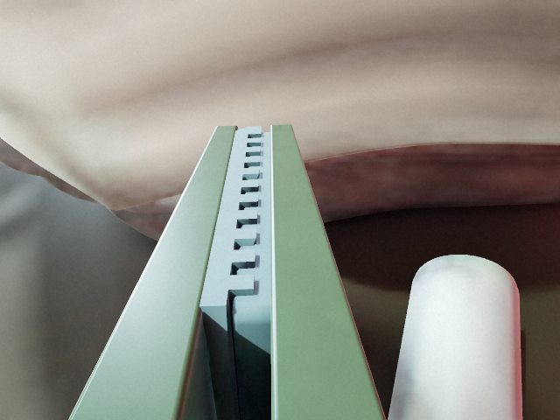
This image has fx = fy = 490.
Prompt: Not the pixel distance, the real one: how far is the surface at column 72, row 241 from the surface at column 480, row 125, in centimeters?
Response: approx 27.4 centimeters

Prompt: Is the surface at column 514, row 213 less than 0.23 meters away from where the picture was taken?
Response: no

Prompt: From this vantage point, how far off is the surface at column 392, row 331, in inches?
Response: Close to 9.8 inches.

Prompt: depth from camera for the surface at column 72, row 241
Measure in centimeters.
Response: It's about 33.4 centimeters away.

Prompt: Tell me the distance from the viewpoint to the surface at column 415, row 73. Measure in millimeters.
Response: The camera is 152 millimeters from the surface at column 415, row 73.

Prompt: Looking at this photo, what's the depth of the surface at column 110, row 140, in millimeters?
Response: The camera is 153 millimeters from the surface at column 110, row 140.

